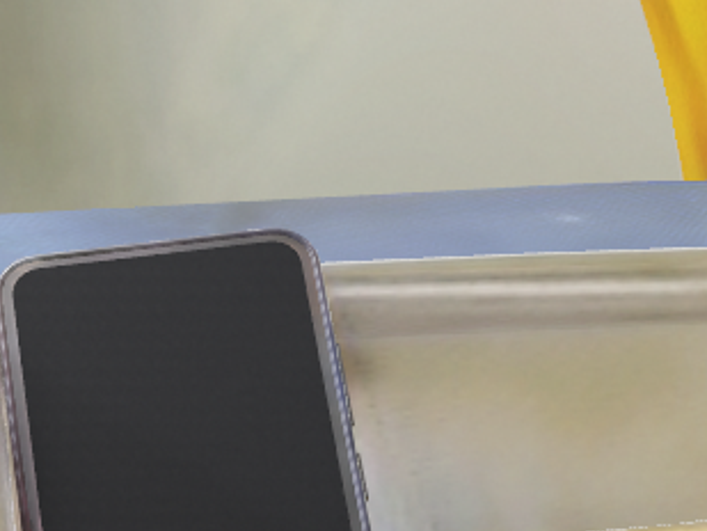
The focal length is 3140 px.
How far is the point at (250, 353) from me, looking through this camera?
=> 734 millimetres
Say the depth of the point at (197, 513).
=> 710 millimetres
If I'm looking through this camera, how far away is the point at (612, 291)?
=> 775 millimetres
